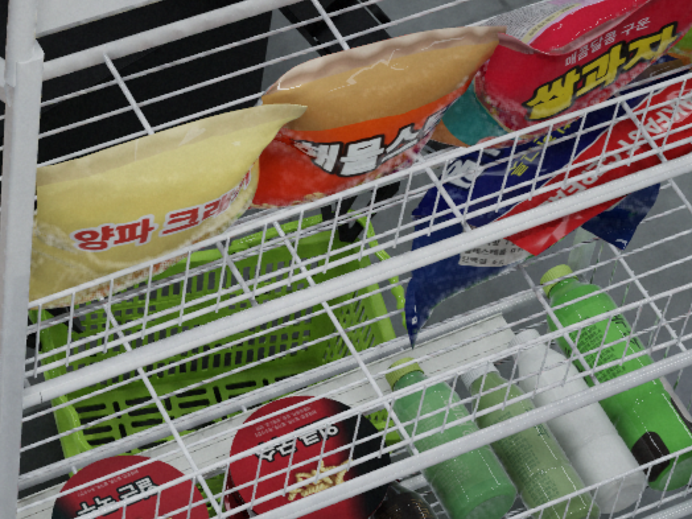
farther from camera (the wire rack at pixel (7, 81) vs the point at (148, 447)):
the point at (148, 447)
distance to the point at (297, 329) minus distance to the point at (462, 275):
0.80 metres
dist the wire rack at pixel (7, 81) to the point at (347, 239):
1.30 metres
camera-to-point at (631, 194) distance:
2.21 metres
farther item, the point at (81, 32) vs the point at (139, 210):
the point at (81, 32)
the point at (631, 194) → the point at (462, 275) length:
0.19 metres
